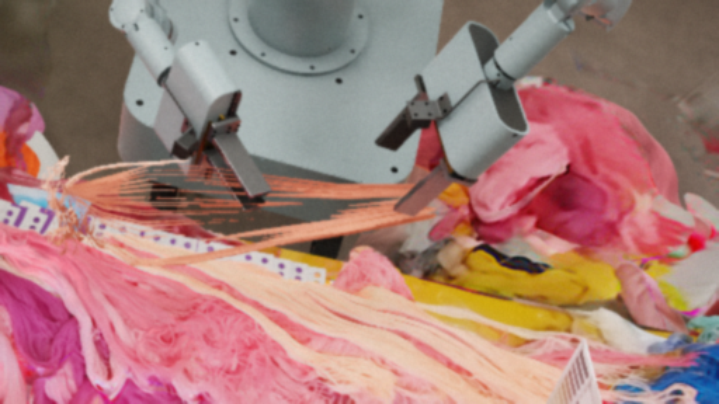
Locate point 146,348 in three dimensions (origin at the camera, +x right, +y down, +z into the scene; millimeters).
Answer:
(-256, 177, 1684)

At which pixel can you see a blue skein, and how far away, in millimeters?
[693, 349], 1842 millimeters

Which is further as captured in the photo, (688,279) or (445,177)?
(688,279)

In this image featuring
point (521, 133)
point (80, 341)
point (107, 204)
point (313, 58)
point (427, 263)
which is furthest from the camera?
point (427, 263)

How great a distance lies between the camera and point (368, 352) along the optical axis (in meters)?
1.72

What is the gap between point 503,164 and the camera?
262.3 centimetres

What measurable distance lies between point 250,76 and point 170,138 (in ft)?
2.25

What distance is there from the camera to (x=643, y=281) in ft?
8.43

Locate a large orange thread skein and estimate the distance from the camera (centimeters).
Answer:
[384,219], 159.7 centimeters

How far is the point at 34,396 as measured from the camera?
166.2 centimetres

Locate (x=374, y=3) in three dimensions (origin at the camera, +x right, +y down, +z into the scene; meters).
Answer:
(0.027, -0.360, 2.529)

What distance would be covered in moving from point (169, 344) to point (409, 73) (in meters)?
0.92

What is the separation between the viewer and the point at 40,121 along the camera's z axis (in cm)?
259.6

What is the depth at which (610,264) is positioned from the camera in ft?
8.61

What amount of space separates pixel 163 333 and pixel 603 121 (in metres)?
1.29

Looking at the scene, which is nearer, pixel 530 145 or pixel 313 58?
pixel 313 58

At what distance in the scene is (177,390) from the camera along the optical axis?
167.3cm

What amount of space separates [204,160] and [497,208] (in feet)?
3.44

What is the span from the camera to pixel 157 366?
166.1 centimetres
